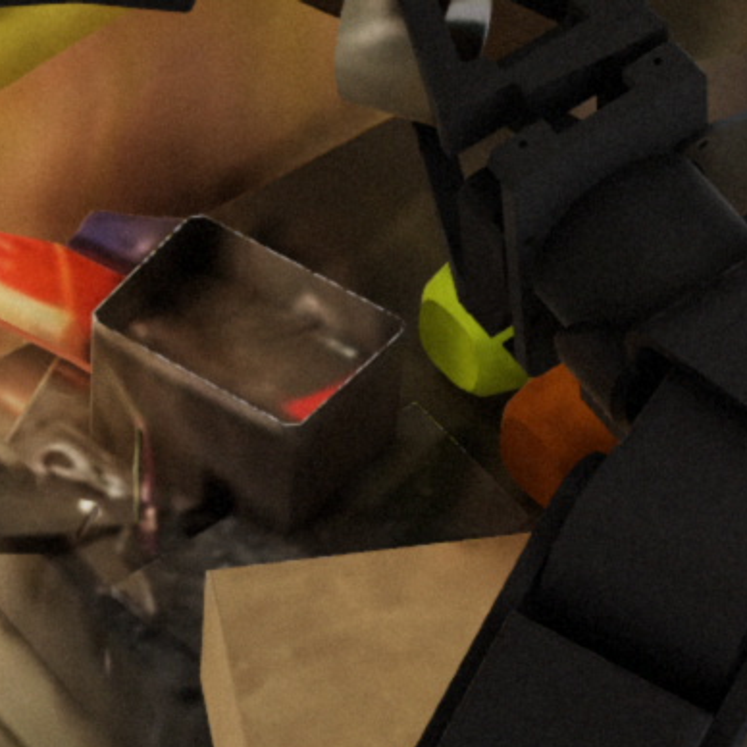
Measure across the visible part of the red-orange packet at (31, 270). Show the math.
Actual size: about 4.4 cm
Edge pixels: (3, 327), (47, 240)
Size in pixels = sqrt((47 - 3)^2 + (327 - 240)^2) = 97 px
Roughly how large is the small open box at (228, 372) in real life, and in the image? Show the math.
Actual size: about 14.5 cm
Edge pixels: (99, 304), (380, 452)
Size in pixels = sqrt((380 - 99)^2 + (452 - 304)^2) = 318 px
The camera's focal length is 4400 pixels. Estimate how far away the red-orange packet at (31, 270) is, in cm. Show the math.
Depth = focal length * actual size / size in pixels = 4400 * 4.4 / 97 = 199.6 cm
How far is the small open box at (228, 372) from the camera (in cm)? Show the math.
Depth = focal length * actual size / size in pixels = 4400 * 14.5 / 318 = 200.6 cm
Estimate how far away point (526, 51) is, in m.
1.22
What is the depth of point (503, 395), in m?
2.02
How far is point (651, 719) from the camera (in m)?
1.14
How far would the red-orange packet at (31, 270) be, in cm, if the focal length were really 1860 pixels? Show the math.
Depth = focal length * actual size / size in pixels = 1860 * 4.4 / 97 = 84.4 cm
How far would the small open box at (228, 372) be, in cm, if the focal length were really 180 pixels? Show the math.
Depth = focal length * actual size / size in pixels = 180 * 14.5 / 318 = 8.2 cm
